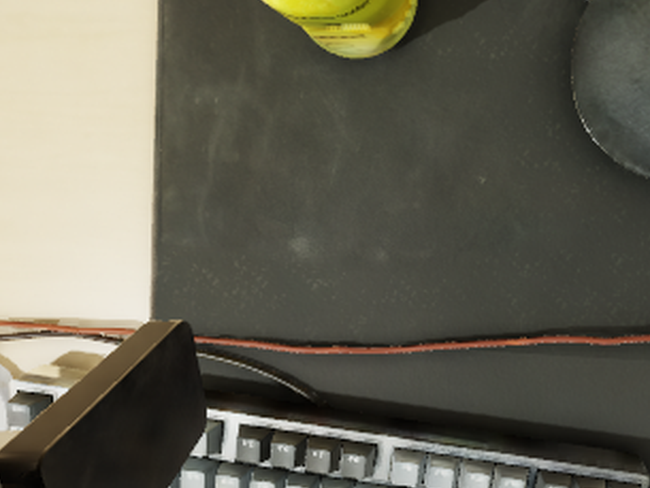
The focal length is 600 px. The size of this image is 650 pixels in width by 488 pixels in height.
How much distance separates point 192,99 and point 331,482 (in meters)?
0.226

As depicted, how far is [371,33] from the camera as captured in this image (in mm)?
282

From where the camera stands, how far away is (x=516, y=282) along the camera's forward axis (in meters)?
0.325

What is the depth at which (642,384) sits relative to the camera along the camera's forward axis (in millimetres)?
310

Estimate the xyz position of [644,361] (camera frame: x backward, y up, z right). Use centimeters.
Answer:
(-30.9, -6.8, 18.6)

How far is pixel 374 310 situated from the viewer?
0.347 metres

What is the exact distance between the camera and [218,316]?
37.2 centimetres

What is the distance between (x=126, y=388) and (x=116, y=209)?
0.311 m

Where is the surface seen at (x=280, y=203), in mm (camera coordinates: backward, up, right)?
(-357, 21, -19)

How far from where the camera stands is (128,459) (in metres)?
0.089

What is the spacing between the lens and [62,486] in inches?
3.00

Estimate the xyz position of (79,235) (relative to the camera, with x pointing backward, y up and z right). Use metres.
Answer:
(-0.393, 0.002, -0.132)

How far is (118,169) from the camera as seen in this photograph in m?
0.383

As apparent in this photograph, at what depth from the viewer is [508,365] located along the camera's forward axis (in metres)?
0.329

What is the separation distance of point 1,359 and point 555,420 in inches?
13.08
